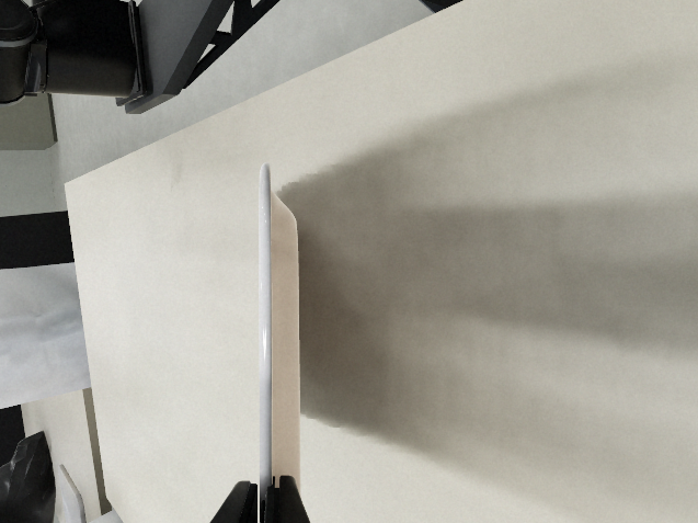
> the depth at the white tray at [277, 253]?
About 12.0 cm.
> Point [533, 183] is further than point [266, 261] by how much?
About 10.6 cm.
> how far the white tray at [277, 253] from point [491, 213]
About 14.6 cm.
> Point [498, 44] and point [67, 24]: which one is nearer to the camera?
Point [498, 44].
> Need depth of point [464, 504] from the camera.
About 28.2 cm.
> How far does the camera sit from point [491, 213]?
About 23.1 cm.
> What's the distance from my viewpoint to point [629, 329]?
About 20.3 cm.
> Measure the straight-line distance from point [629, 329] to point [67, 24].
About 48.2 cm.
